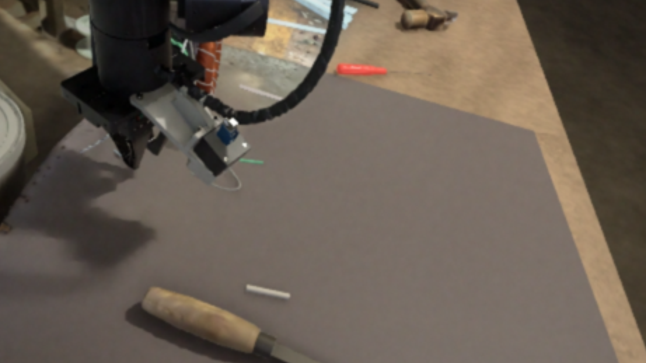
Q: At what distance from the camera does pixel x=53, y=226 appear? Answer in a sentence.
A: The camera is separated from pixel x=53, y=226 by 19.6 in.
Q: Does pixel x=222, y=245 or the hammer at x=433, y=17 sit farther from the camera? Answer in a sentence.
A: Checking pixel x=222, y=245 against the hammer at x=433, y=17, the farther from the camera turns out to be the hammer at x=433, y=17.
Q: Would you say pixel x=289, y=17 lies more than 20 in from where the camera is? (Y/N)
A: Y
